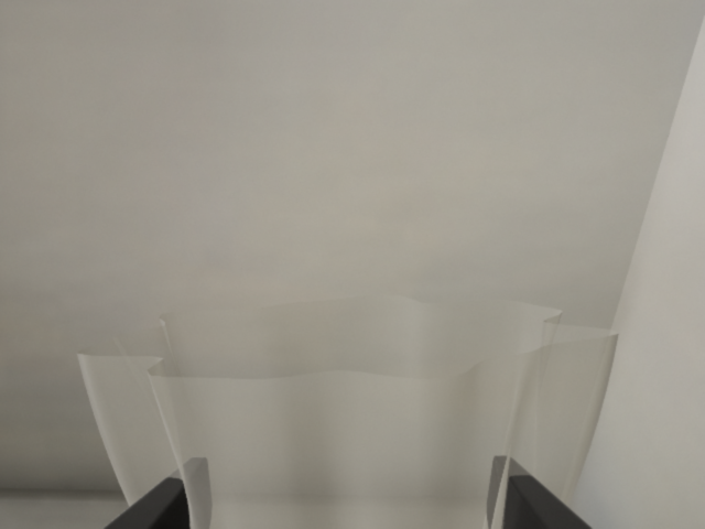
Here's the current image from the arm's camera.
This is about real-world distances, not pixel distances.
range point x=259, y=234 to point x=666, y=371	252 millimetres
range point x=650, y=387 to point x=564, y=266	87 millimetres
range point x=98, y=326 to point x=94, y=172	118 millimetres
lens-to-point x=98, y=326 distance	400 millimetres
point x=564, y=266 distance to camera	359 millimetres
point x=650, y=387 depth value	338 millimetres
point x=259, y=234 camera depth	357 millimetres
